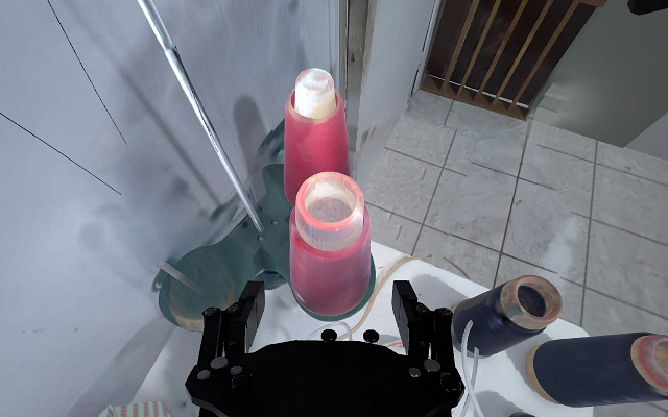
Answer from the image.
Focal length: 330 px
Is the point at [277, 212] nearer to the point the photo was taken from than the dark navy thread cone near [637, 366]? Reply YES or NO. NO
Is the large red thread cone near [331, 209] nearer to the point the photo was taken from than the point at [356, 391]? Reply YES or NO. NO
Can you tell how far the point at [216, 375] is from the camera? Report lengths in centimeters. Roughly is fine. Approximately 11cm
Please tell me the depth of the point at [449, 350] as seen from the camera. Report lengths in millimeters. Approximately 124mm
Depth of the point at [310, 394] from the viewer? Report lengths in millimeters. Approximately 101mm
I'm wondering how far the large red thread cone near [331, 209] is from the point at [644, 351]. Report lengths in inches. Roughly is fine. Approximately 11in
